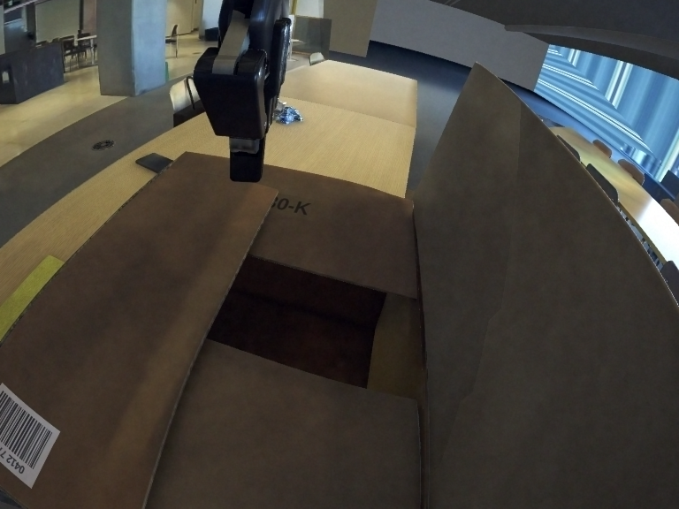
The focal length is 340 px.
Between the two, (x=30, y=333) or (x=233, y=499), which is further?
(x=30, y=333)

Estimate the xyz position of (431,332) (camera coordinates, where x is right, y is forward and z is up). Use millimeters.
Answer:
(74, 265, -64)

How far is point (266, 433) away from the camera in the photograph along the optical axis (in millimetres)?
195

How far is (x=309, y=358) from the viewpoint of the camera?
1.727 ft

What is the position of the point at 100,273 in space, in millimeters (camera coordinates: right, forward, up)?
(-219, 258, -17)

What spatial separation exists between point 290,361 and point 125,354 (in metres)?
0.33

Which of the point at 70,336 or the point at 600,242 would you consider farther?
the point at 70,336

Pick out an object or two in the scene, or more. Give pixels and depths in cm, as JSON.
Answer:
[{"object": "crumpled shiny wrapper", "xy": [291, 116], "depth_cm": 135.4}]

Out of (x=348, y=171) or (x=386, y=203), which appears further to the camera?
(x=348, y=171)

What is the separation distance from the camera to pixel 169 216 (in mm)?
337

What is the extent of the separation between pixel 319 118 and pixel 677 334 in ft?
5.05

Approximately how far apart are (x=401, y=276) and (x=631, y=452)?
268 mm

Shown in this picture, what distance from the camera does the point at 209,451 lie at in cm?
17.7

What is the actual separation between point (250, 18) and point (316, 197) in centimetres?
29.5

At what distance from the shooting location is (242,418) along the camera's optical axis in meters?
0.20

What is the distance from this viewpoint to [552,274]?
15.3 cm

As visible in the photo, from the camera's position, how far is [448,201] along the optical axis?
306 millimetres

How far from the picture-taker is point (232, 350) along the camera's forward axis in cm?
24.1
